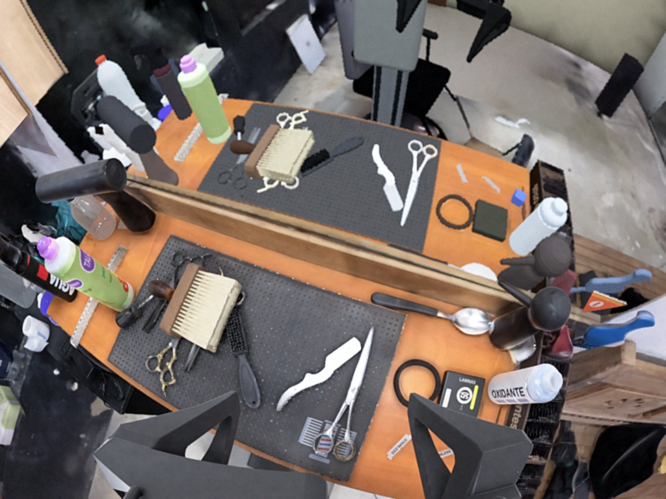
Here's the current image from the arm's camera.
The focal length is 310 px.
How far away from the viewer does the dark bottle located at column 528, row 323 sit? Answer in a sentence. That's 0.314 meters.
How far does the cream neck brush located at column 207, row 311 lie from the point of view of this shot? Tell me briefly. Somewhere near 0.379 meters.
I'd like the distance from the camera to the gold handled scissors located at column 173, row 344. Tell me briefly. Roughly 0.395 meters from the viewpoint.
